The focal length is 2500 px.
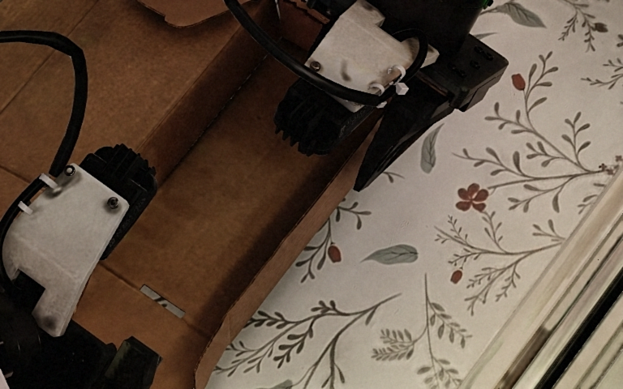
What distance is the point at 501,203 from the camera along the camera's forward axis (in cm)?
143.5

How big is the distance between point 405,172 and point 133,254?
0.164 metres

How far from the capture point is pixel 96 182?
120.7cm

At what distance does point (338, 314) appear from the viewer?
1407 mm

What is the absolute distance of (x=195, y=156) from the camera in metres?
1.442

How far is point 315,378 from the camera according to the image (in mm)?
1391

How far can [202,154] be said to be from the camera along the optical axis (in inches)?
56.78

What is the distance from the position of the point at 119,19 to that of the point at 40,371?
0.998 feet

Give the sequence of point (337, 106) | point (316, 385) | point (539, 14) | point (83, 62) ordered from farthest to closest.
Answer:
point (539, 14) > point (316, 385) > point (337, 106) > point (83, 62)

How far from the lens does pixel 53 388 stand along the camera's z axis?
1.212 m

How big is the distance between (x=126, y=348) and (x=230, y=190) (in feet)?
0.754

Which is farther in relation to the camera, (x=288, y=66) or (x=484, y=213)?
(x=484, y=213)

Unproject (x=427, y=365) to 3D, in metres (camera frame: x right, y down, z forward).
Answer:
(0.065, 0.095, 1.395)

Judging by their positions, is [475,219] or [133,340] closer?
[133,340]

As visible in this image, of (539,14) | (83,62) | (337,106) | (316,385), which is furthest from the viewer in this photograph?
(539,14)

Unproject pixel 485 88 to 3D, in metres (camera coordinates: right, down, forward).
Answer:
(0.094, -0.057, 1.344)

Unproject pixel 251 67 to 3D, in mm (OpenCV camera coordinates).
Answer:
(-35, -74, 1459)

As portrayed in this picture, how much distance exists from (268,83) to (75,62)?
11.50 inches

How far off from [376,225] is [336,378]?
95 mm

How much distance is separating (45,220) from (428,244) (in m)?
0.294

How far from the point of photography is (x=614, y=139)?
57.14 inches

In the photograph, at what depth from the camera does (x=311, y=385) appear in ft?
4.560

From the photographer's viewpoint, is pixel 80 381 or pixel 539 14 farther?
pixel 539 14
